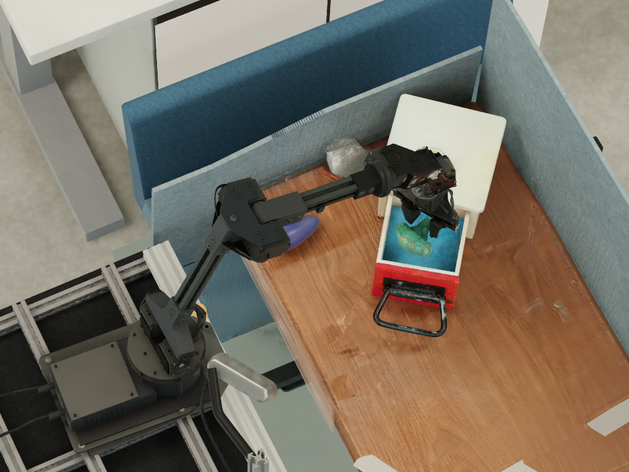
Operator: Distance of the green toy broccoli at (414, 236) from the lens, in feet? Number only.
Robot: 10.7
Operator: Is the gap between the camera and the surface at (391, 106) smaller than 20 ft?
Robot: Yes.
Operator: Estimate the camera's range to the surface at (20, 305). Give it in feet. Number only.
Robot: 10.9
